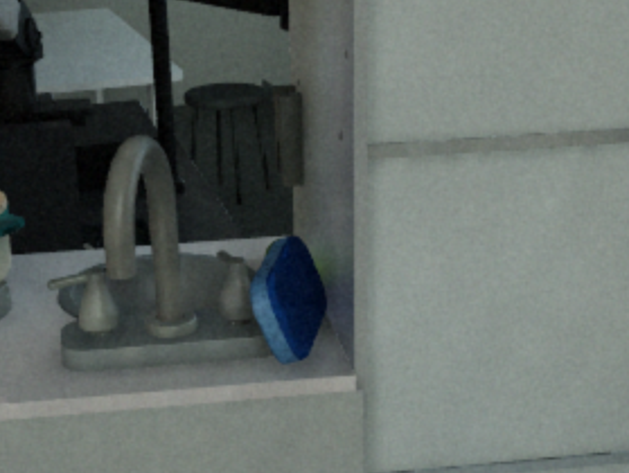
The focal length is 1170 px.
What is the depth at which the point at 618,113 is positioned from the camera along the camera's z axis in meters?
0.77

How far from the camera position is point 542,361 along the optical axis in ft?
2.70

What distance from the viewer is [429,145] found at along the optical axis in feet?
2.48

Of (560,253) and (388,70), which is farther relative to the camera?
(560,253)

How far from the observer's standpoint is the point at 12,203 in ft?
4.99

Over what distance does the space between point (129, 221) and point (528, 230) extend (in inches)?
10.52

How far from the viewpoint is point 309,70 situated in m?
0.90

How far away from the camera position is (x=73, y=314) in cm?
89.3

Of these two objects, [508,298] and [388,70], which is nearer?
[388,70]

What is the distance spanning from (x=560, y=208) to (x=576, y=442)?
7.11 inches

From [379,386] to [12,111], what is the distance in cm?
88.3

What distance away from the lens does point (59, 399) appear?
2.486 ft

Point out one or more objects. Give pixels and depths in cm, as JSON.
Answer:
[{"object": "blue sponge", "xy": [280, 305], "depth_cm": 78.1}]

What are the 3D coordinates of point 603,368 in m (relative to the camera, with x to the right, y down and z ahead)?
(0.204, 0.094, 0.833)

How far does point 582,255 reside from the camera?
80.2 centimetres

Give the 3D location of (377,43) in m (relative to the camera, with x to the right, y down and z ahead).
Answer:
(0.039, -0.119, 0.732)

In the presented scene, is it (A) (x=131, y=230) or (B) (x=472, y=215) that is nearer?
(A) (x=131, y=230)

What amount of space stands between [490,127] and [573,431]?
239 millimetres
